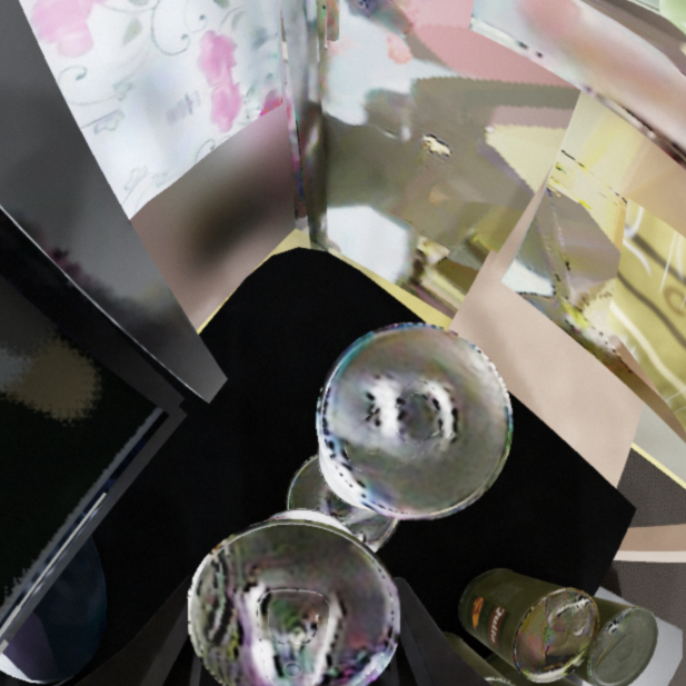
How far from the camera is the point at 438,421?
10.8 centimetres

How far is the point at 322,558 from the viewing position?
0.09 metres

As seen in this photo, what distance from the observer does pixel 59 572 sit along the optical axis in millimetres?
175

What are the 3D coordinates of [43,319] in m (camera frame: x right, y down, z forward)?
(-0.086, -0.007, 0.099)

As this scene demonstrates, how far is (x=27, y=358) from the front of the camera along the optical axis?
0.10m

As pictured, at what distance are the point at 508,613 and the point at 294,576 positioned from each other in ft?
0.51

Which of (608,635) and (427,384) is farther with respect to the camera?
(608,635)

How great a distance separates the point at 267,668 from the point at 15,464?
0.368ft

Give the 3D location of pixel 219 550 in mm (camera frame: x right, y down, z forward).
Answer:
(-30, 51, 91)

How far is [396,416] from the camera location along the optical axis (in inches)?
4.24

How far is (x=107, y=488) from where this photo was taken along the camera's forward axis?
184mm

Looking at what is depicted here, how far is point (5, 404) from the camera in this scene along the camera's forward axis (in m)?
0.10

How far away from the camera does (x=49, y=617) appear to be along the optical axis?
0.20 m

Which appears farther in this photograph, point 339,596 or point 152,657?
point 339,596

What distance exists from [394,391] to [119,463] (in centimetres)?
15.9

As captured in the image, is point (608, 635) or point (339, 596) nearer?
point (339, 596)

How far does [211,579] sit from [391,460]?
0.06 meters
